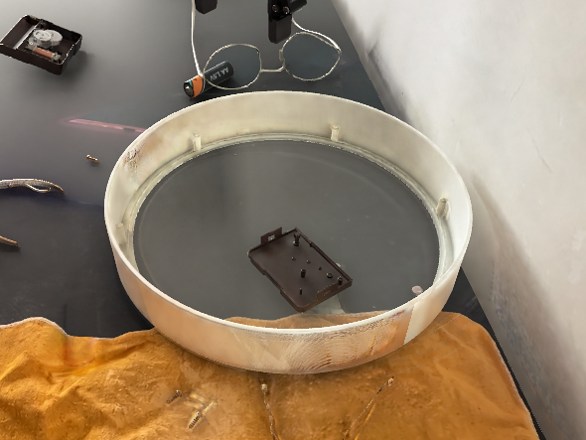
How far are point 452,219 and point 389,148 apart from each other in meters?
0.079

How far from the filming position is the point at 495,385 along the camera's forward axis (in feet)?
1.062

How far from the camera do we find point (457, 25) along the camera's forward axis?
417 mm

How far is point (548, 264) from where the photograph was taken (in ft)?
1.086

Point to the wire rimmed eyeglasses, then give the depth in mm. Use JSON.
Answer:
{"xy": [225, 69], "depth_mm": 505}

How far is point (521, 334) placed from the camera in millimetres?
363

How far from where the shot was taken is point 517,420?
30.4 cm

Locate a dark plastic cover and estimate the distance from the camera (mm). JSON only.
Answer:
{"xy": [304, 259], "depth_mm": 369}

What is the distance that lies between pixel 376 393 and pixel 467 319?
0.077 meters

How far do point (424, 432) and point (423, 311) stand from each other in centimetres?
6.1

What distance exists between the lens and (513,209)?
1.188 ft

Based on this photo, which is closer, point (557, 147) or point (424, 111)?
point (557, 147)

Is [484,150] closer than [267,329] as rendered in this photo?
No

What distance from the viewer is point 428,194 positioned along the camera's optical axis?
428mm

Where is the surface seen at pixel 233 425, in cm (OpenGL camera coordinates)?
(-2.9, -10.2, -30.0)

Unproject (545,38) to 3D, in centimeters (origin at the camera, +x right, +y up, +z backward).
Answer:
(13.1, 9.4, -31.9)

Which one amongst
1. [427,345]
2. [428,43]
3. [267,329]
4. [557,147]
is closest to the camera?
[267,329]

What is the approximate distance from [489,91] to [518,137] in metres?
0.044

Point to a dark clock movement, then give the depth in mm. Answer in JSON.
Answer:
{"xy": [50, 56], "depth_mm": 521}

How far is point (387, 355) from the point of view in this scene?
0.333 meters
